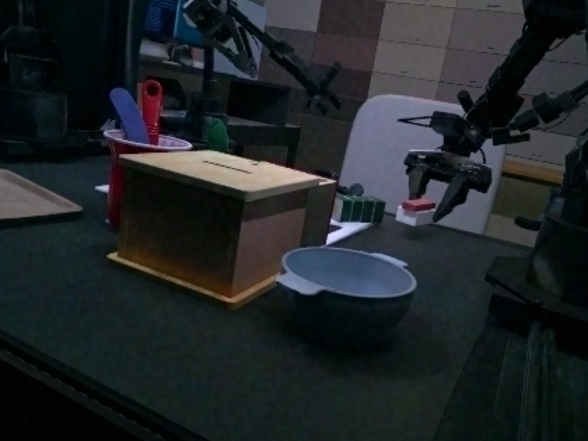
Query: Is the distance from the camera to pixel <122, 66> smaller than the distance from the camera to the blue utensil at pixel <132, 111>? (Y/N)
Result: N
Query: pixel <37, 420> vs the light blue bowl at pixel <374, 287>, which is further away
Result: the light blue bowl at pixel <374, 287>
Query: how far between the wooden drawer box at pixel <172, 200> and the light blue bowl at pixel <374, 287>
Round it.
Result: 21 cm
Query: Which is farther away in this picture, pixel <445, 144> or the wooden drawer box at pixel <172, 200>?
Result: pixel <445, 144>
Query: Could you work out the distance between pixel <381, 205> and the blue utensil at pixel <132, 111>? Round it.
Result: 41 cm
